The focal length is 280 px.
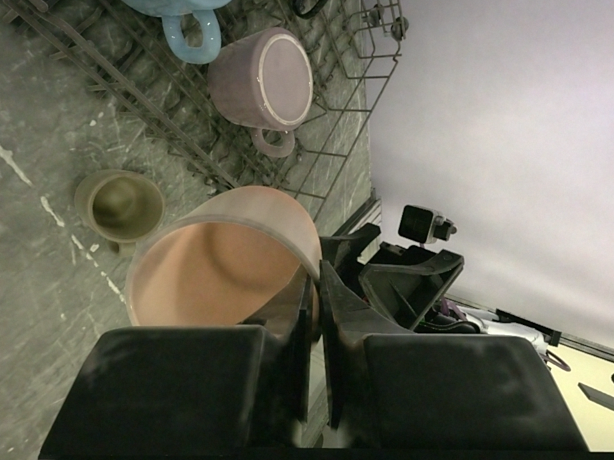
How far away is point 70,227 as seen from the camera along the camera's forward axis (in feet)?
0.90

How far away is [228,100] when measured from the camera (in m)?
0.32

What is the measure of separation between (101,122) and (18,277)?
15.9cm

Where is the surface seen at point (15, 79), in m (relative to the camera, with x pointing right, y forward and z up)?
(-0.229, 0.226, 0.118)

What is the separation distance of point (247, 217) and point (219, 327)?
7.9 centimetres

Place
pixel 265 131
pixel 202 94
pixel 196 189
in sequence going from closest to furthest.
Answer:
1. pixel 202 94
2. pixel 196 189
3. pixel 265 131

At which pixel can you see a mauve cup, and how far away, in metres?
[266, 93], 0.299 metres

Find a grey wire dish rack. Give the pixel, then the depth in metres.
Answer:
(225,183), 0.304 metres

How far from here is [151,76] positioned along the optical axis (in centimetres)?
28.4

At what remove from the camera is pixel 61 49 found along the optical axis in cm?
19.7

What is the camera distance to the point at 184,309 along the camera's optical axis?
0.522 feet

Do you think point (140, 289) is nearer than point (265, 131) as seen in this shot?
Yes

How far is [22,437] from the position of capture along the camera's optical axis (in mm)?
283

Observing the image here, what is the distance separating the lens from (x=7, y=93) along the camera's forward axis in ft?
0.74

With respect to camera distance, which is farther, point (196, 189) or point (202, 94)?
point (196, 189)

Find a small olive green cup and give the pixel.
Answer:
(111,211)

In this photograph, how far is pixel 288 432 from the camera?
6.4cm

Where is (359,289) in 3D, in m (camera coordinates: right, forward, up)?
(0.057, 0.303, -0.064)

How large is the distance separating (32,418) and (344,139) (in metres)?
0.62

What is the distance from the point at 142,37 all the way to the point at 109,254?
22.4 cm
